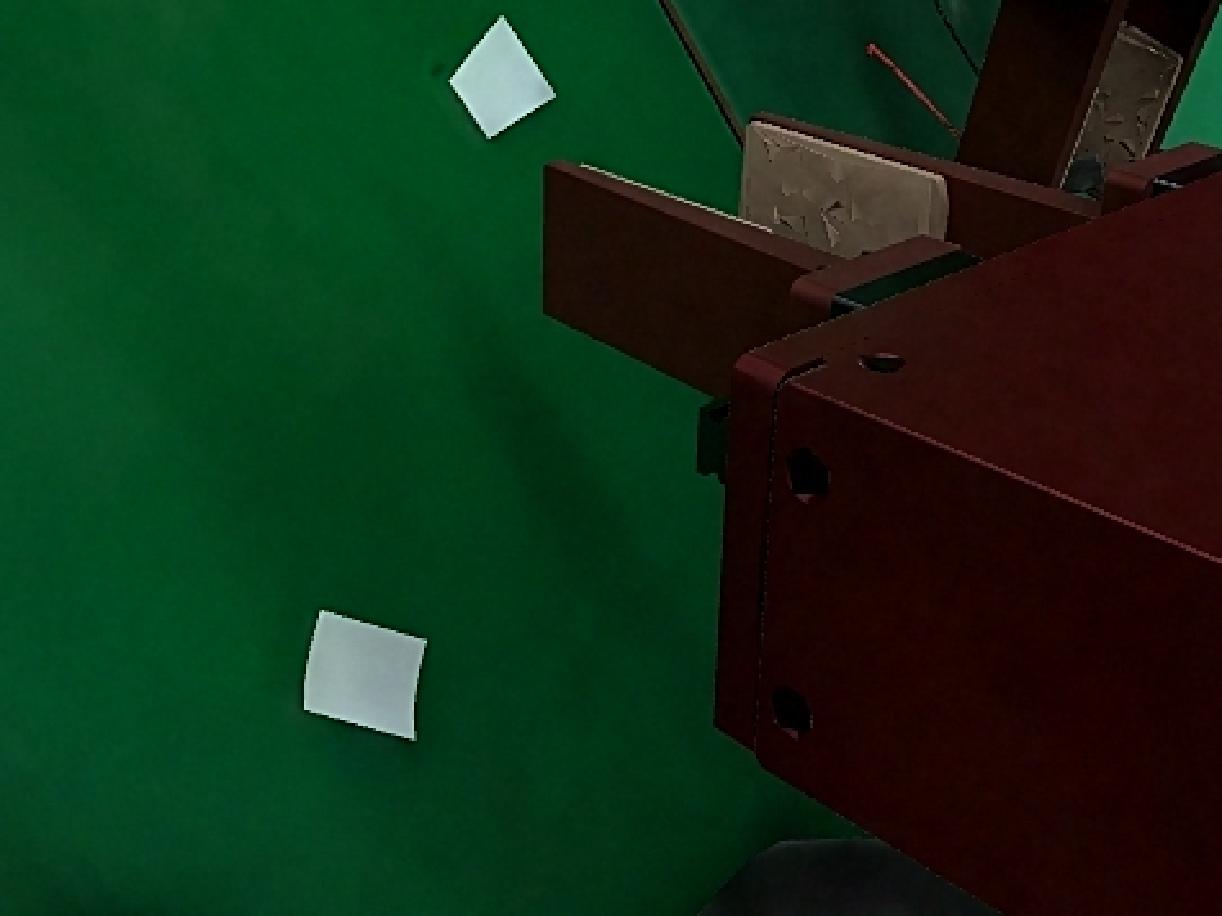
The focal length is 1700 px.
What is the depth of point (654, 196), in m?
0.234
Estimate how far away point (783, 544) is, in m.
0.161
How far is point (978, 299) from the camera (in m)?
0.178
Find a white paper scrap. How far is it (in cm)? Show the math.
Location: (508, 70)
Edge pixels: (476, 48), (522, 117)
Span in pixels = √((522 − 476)² + (117 − 48)²) = 83 px
Real span ≈ 1.5 cm
Depth = focal length × real span ÷ span in pixels = 1700 × 1.5 ÷ 83 = 30.7 cm
